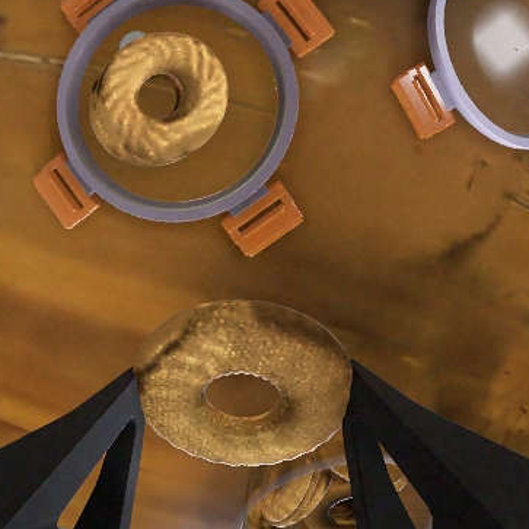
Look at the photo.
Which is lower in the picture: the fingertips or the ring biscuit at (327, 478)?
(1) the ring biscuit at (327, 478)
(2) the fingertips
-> (1)
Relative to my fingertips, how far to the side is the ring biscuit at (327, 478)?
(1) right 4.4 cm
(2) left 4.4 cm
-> (1)
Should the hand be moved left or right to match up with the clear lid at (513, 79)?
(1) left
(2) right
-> (2)
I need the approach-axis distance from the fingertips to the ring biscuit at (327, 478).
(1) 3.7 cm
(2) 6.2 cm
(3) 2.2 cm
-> (1)
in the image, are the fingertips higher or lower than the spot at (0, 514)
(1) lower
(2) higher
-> (2)
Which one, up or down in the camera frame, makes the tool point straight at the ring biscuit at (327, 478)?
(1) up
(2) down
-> (2)
